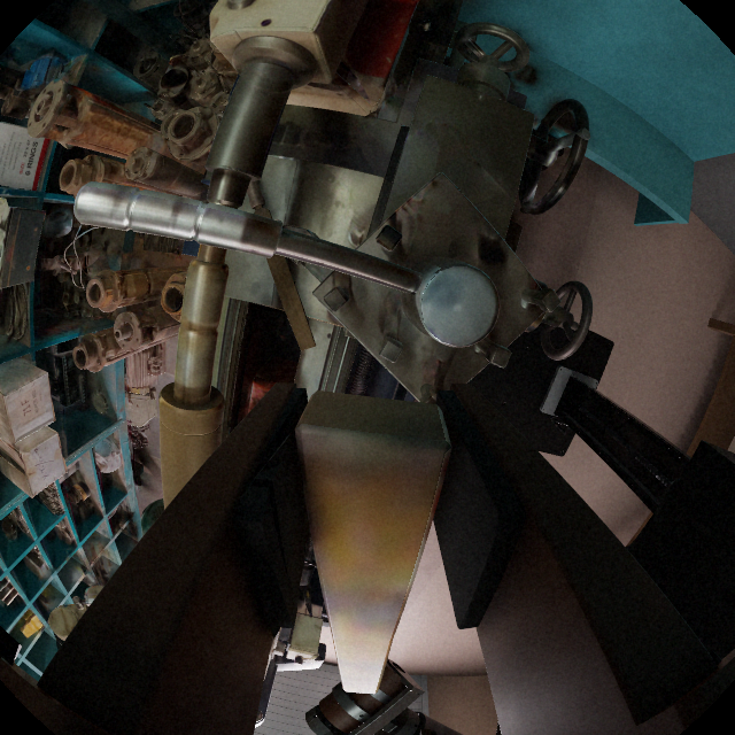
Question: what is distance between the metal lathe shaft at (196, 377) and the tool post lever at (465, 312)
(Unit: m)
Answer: About 0.234 m.

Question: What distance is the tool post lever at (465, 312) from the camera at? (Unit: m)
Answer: About 0.152 m.

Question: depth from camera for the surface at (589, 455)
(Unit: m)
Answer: About 1.504 m.

